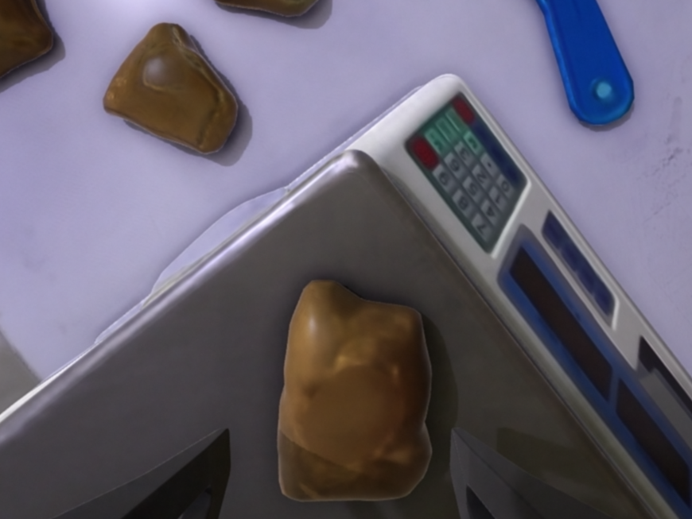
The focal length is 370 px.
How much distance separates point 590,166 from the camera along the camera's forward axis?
23.7cm

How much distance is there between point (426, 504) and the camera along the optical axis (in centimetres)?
16.5

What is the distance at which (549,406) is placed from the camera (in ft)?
0.50

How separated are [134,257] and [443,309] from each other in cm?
21.8

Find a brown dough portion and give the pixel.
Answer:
(334, 443)

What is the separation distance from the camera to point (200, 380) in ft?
0.50

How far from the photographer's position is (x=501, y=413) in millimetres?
154

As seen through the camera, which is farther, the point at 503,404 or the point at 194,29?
the point at 194,29

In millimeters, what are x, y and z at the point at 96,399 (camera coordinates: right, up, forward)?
(-97, -53, 154)

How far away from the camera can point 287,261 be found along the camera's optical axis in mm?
140

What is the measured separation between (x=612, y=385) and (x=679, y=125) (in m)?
0.17

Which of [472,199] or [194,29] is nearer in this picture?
[472,199]

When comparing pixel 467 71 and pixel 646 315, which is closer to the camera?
pixel 467 71

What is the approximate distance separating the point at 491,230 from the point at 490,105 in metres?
0.10

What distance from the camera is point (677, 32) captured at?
0.21m

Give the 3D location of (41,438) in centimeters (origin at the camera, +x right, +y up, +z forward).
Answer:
(-12.0, -6.9, 15.8)

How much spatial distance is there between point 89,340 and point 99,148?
0.448ft

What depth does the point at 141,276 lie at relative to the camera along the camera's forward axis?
0.865 ft
